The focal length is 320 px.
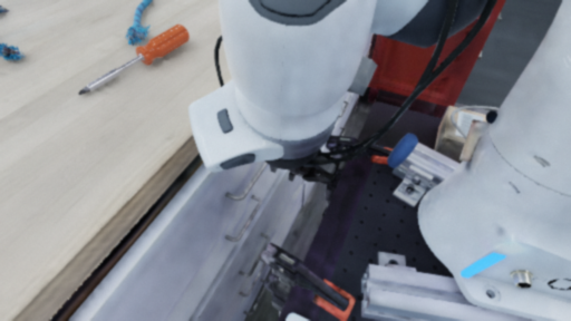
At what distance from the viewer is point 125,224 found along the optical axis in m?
0.324

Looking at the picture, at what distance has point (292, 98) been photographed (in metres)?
0.182

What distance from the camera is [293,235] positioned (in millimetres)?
1248

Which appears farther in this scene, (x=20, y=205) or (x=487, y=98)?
(x=487, y=98)

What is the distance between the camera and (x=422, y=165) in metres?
0.455

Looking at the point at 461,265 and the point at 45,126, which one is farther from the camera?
the point at 45,126

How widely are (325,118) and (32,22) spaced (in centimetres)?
65.2

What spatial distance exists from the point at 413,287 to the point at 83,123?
1.428 ft

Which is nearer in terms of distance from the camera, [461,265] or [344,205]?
[461,265]

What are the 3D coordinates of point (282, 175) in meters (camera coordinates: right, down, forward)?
(-0.007, 0.037, 0.774)

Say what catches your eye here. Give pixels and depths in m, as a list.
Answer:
- blue rope (133, 29): 0.545 m
- orange screwdriver (171, 37): 0.493 m

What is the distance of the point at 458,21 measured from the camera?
0.211 meters

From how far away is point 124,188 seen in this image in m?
0.327

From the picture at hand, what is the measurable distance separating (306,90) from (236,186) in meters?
0.348

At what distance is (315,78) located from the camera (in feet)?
0.547

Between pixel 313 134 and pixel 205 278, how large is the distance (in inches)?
16.57

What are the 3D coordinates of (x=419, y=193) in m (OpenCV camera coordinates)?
(0.199, 0.049, 0.469)

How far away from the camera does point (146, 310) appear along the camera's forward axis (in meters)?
0.370
